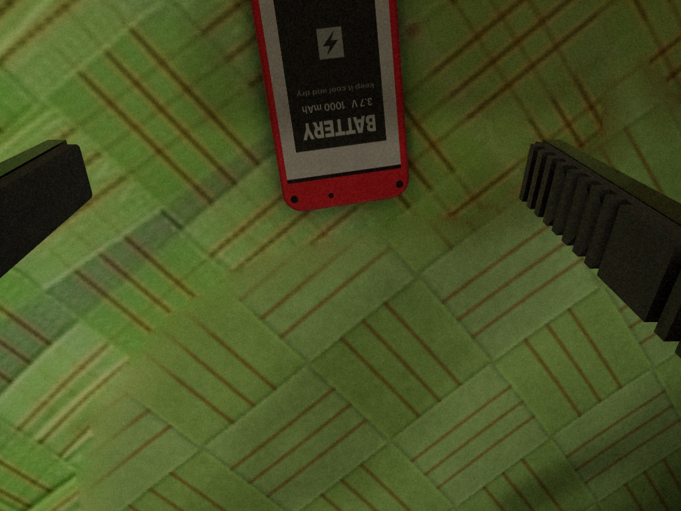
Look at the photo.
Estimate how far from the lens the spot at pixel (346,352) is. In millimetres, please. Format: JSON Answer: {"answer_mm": 198}
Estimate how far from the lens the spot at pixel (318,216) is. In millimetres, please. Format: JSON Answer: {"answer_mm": 177}
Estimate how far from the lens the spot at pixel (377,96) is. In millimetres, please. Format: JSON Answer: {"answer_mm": 153}
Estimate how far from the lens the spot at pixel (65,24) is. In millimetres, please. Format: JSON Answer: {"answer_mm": 146}
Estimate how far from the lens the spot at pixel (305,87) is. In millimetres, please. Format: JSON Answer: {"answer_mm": 149}
